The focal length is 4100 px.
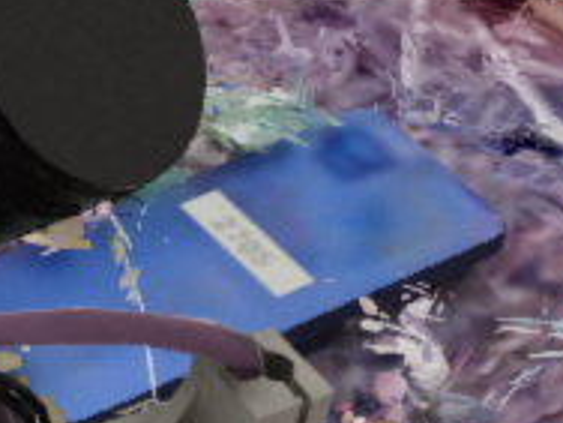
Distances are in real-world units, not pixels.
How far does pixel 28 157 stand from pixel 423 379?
0.355 meters

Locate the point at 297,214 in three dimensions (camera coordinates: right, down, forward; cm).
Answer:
(0.5, 0.1, 125.2)

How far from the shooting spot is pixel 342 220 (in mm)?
1250

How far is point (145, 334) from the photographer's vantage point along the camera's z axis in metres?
0.710

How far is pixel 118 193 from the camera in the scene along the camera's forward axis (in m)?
0.758

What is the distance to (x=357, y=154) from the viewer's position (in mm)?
1275

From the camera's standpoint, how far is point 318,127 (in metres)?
1.269

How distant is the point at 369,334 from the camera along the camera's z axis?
1.233 m

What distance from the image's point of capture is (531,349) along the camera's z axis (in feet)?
4.085

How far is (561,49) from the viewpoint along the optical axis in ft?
4.462

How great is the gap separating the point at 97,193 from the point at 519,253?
522mm

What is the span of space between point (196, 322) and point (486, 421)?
19.74 inches

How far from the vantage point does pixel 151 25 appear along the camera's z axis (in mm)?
771

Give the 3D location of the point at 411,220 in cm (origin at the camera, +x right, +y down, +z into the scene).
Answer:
(4.0, 0.3, 125.1)

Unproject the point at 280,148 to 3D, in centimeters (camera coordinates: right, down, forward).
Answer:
(0.0, -2.0, 127.6)
